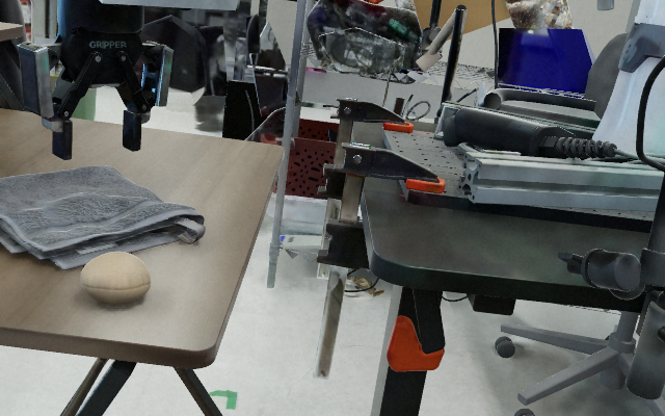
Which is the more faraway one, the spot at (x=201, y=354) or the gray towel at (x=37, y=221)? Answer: gray towel at (x=37, y=221)
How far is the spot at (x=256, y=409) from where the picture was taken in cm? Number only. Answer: 165.8
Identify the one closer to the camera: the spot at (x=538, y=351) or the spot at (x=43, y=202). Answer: spot at (x=43, y=202)
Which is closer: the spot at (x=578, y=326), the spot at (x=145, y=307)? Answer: spot at (x=145, y=307)
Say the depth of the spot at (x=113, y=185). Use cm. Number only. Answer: 76.4
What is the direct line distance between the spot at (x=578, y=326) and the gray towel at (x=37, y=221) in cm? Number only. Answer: 201.1
